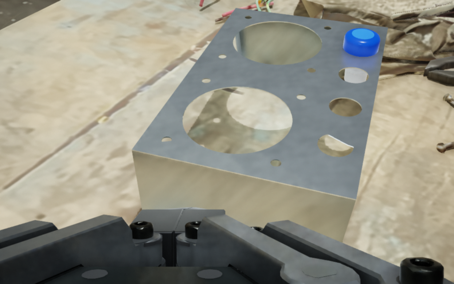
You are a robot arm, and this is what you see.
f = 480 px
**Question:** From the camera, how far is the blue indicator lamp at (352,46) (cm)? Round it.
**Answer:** 37 centimeters

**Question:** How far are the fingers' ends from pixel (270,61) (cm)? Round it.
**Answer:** 31 centimeters

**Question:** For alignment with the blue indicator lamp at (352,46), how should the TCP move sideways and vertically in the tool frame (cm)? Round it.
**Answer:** Right 11 centimeters, up 8 centimeters

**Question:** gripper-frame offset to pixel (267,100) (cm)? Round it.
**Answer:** Right 5 centimeters, up 4 centimeters, forward 26 centimeters

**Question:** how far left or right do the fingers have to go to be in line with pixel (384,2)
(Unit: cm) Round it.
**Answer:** Right 17 centimeters

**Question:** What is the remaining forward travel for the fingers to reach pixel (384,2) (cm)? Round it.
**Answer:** 31 centimeters

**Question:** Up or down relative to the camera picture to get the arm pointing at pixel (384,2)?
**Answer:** Up

